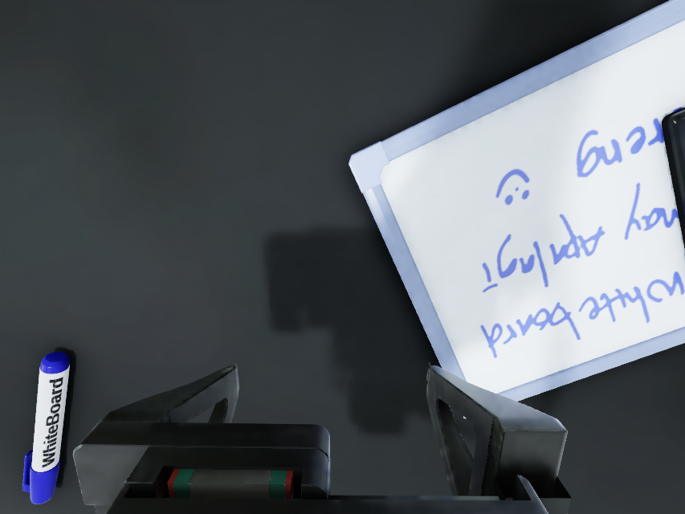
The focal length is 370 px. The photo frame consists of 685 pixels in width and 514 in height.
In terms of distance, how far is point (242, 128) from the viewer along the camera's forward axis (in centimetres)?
21.0

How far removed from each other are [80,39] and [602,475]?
454 millimetres

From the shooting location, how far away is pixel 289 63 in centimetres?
20.0

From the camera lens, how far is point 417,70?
20.1cm

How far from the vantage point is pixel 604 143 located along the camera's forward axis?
207 mm

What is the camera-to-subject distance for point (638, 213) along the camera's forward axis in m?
0.219

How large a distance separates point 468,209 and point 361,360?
0.404ft

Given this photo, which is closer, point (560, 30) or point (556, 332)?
point (560, 30)

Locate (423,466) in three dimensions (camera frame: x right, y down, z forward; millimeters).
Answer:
(62, 162, 290)

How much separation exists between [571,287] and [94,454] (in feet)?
0.822

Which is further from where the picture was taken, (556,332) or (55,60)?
(556,332)

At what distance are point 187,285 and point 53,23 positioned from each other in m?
0.158

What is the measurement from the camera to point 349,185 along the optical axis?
22.1cm

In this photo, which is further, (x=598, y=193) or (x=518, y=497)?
(x=598, y=193)

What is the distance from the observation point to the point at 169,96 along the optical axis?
8.04 inches

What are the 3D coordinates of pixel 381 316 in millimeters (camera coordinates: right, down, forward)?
(25, 40, 249)

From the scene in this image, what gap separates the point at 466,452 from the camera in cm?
15.4

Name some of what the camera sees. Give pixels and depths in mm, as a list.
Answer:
- white marker (42,461): 266 mm
- small white whiteboard (530,219): 220 mm
